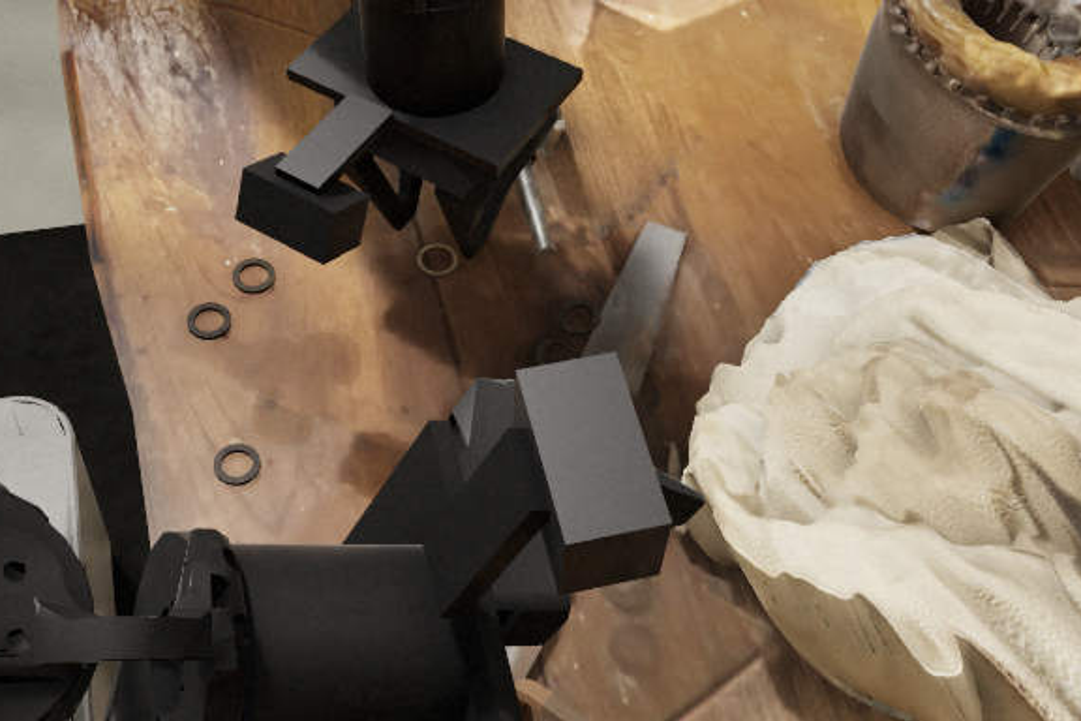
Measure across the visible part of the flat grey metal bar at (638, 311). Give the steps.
True size ≈ 2.7 cm
Opposite edges: (606, 301), (662, 319)
Size in pixels = √((662 − 606)² + (319 − 301)²) = 59 px
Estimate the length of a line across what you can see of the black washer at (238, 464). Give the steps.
True size ≈ 2.0 cm
Opposite edges: (213, 464), (260, 464)
Size in pixels = 260 − 213 = 47 px
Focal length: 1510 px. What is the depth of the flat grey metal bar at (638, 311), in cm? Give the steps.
Distance = focal length × true size ÷ size in pixels = 1510 × 2.7 ÷ 59 = 69.1 cm
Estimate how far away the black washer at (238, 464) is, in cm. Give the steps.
Distance = focal length × true size ÷ size in pixels = 1510 × 2.0 ÷ 47 = 64.3 cm
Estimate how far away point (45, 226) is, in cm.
168.6
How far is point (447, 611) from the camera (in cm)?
33.7
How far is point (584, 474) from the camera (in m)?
0.305
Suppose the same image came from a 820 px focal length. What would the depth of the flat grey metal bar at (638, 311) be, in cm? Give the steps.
Distance = focal length × true size ÷ size in pixels = 820 × 2.7 ÷ 59 = 37.5 cm
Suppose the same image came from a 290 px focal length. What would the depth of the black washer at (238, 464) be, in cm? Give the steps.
Distance = focal length × true size ÷ size in pixels = 290 × 2.0 ÷ 47 = 12.3 cm
